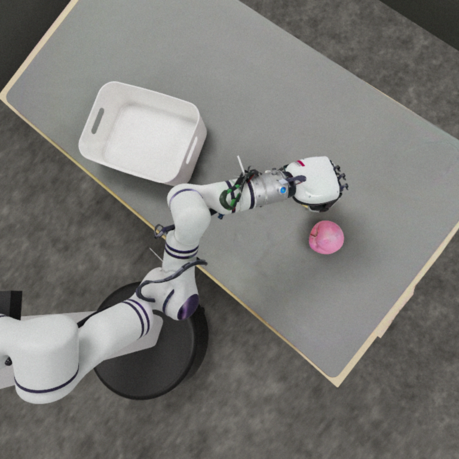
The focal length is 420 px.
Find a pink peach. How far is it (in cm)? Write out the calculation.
Position in the image: (324, 242)
Opposite edges: (309, 237), (343, 237)
Size in the image = 343 - 309 = 34 px
True size ≈ 7.7 cm
Distance = focal length × true size / size in the image = 420 × 7.7 / 34 = 95.1 cm
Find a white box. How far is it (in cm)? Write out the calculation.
Position in the image: (133, 125)
Opposite edges: (89, 115), (200, 151)
Size in the image = √((200 - 89)² + (151 - 115)²) = 117 px
True size ≈ 29.0 cm
Distance = focal length × true size / size in the image = 420 × 29.0 / 117 = 104.1 cm
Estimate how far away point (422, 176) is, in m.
0.998
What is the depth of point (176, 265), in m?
0.748
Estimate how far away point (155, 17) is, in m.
1.168
